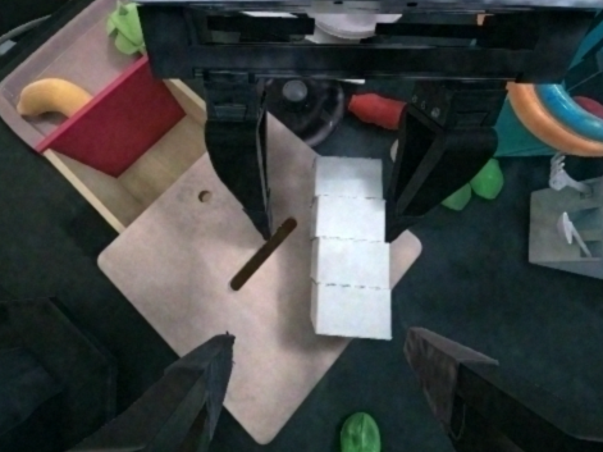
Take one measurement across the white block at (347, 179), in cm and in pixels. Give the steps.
Physical span ≈ 3.7 cm
Edge pixels: (311, 181), (382, 179)
Span in pixels = √((382 - 311)² + (181 - 179)²) = 71 px
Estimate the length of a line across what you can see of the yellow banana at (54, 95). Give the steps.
Physical span ≈ 3.3 cm
Edge pixels: (54, 111), (56, 78)
Span in pixels = √((56 - 54)² + (111 - 78)²) = 33 px
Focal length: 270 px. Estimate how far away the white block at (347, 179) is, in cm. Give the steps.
Distance = focal length · physical span / span in pixels = 270 · 3.7 / 71 = 14.1 cm
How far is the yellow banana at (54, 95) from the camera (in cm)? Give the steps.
Distance = focal length · physical span / span in pixels = 270 · 3.3 / 33 = 27.0 cm
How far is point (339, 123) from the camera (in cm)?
30.1
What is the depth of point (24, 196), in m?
0.29
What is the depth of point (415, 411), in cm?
24.7
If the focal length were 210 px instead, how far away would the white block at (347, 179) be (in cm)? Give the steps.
Distance = focal length · physical span / span in pixels = 210 · 3.7 / 71 = 10.9 cm
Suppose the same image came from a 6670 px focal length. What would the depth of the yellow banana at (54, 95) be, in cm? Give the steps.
Distance = focal length · physical span / span in pixels = 6670 · 3.3 / 33 = 667.0 cm
